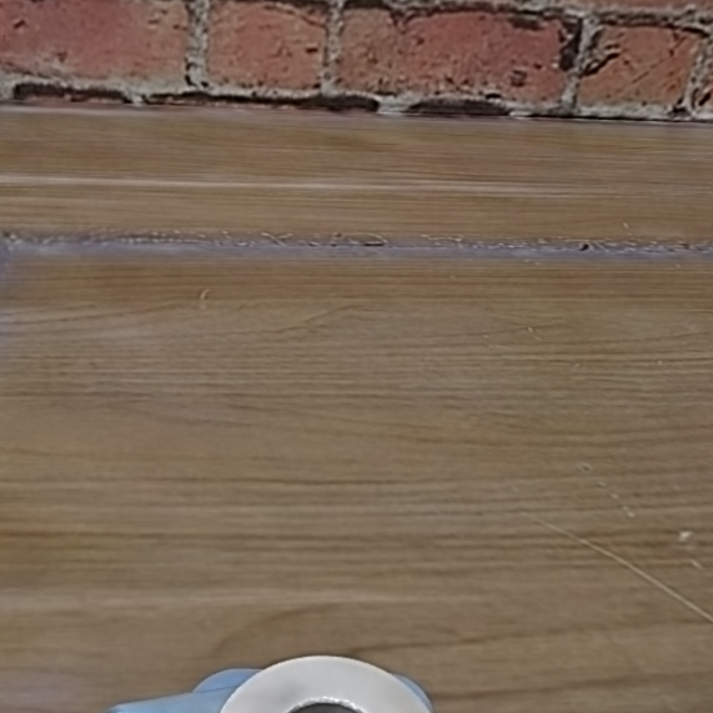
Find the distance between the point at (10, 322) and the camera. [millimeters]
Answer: It's roughly 327 mm from the lens.
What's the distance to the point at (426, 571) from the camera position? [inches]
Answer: 8.7 in, roughly.
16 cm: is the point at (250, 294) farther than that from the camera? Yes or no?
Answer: Yes
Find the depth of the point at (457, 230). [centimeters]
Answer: 46.0 cm, roughly.
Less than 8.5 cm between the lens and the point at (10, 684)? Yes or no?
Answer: No
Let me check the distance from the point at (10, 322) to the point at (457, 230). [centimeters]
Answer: approx 24.2 cm
